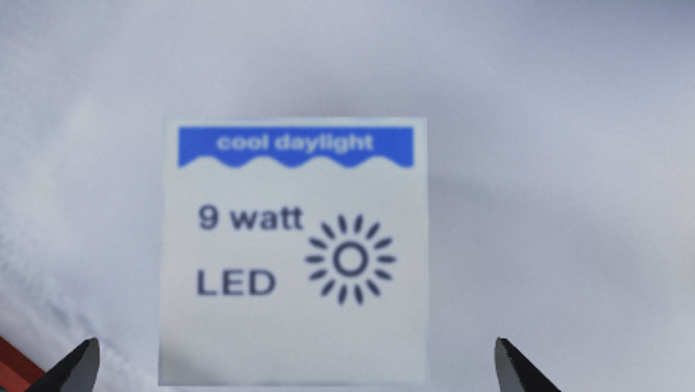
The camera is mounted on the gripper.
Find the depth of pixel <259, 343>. Looks like 0.188 m.
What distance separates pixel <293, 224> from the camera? Maybe 0.190 m.
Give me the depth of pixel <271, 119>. It's about 0.191 m away.
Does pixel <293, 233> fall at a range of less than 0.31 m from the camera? yep
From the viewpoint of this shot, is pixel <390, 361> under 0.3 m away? yep
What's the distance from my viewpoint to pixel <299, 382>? Depth: 0.187 m.
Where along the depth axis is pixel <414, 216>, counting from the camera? I'd estimate 0.190 m.
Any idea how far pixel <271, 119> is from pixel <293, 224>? Estimated: 0.023 m.
